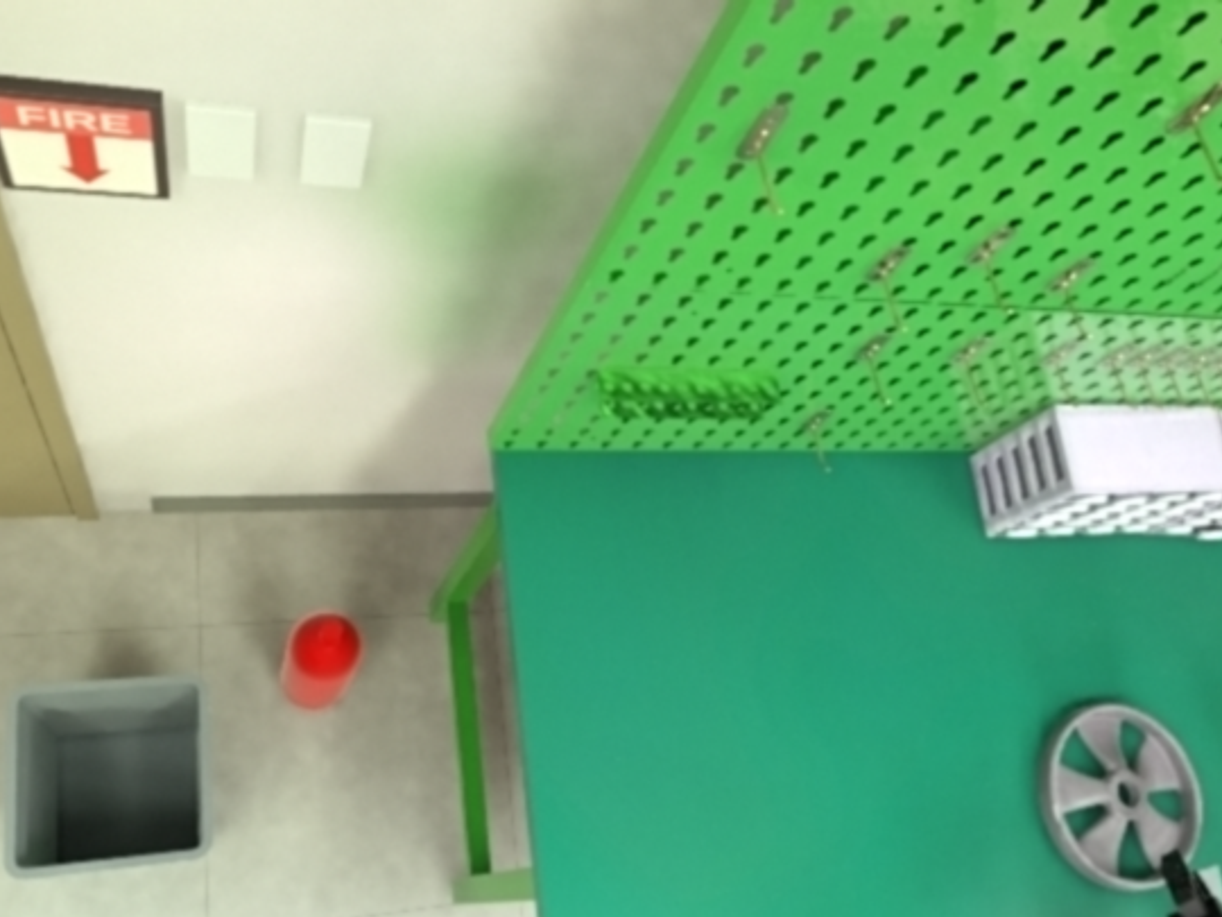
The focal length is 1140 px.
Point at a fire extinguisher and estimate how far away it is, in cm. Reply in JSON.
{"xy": [320, 680], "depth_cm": 203.8}
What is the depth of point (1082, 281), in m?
1.37
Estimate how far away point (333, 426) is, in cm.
204.4
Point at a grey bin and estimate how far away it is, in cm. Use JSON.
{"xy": [121, 757], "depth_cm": 217.4}
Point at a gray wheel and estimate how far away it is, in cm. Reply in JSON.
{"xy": [1148, 773], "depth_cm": 186.2}
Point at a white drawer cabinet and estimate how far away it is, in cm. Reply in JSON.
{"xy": [1026, 494], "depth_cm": 184.5}
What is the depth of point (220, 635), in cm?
230.3
